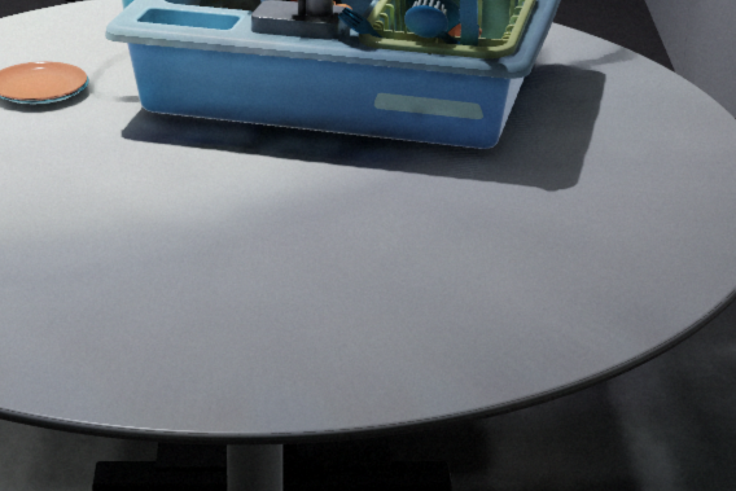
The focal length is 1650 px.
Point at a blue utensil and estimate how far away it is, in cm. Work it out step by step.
Location: (436, 22)
Edge pixels: (430, 37), (439, 1)
Apparent span = √((439 − 430)² + (37 − 1)²) = 37 px
Real span ≈ 3.3 cm
Depth = focal length × real span / apparent span = 1650 × 3.3 / 37 = 147.2 cm
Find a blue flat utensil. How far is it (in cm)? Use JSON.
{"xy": [467, 9], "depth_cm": 142.7}
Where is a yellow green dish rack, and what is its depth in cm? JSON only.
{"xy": [485, 49], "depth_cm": 142.9}
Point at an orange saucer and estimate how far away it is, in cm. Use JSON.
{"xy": [26, 83], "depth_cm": 163.6}
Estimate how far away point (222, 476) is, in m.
2.646
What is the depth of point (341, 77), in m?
1.483
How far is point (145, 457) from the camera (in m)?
2.874
